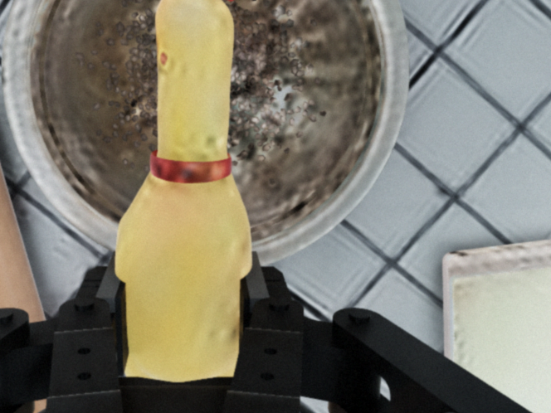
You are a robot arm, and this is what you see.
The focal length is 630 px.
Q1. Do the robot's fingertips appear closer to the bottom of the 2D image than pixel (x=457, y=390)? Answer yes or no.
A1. no

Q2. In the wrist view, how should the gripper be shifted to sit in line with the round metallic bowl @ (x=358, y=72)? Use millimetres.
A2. 60 millimeters to the right / 61 millimeters up

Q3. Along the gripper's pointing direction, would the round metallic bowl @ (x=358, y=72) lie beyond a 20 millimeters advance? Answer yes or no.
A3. yes

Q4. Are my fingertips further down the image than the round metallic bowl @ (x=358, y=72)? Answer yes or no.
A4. yes

